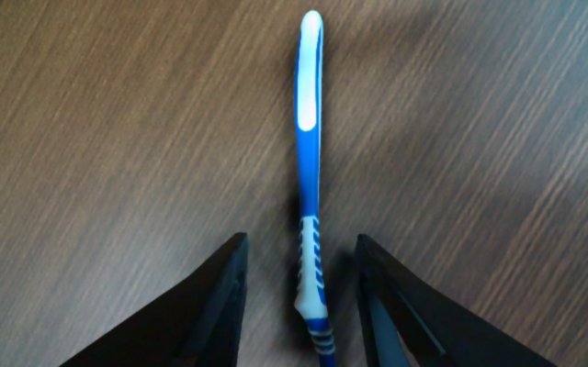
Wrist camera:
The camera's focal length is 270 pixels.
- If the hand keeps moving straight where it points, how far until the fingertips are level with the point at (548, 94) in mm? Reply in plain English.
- It's 26 millimetres.
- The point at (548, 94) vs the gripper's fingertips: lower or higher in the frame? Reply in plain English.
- The point at (548, 94) is higher in the frame.
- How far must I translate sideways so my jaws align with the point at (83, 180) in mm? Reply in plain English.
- Estimate: 98 millimetres left.
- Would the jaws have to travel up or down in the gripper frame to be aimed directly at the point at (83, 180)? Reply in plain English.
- It's up in the gripper's frame.
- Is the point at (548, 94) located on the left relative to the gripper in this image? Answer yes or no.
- no
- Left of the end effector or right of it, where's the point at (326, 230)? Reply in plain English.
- The answer is right.
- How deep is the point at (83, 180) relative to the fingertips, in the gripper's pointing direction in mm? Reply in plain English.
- 30 millimetres in the pointing direction.
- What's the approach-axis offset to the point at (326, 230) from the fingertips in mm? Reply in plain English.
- 8 millimetres more.
